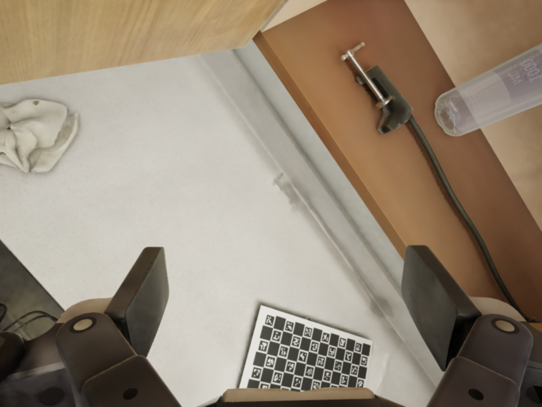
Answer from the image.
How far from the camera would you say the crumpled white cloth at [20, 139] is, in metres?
Approx. 0.674 m.

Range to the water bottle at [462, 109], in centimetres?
Approx. 53.1 cm.

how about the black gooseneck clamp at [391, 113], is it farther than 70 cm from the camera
No.

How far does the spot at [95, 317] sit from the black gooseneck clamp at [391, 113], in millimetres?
Approx. 464 mm.

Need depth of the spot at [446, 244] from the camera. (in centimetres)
Approx. 51.5 cm.

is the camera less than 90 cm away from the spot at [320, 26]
Yes.

